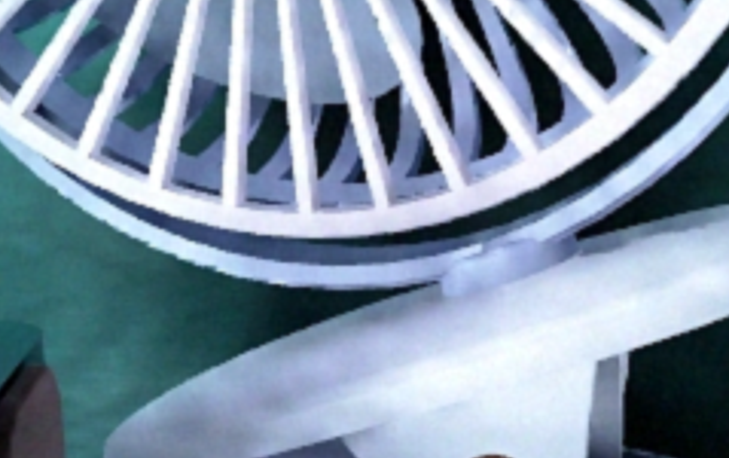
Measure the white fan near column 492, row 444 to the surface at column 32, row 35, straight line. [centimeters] approx. 13.7 centimeters
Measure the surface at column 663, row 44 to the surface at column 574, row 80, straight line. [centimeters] approx. 1.2 centimeters
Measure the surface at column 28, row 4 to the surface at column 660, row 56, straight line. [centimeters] approx. 10.6 centimeters
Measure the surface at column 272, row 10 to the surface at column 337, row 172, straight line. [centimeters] approx. 2.9 centimeters
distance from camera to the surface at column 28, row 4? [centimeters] approx. 21.6 centimeters
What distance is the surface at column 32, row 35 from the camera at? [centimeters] approx. 25.6 centimeters
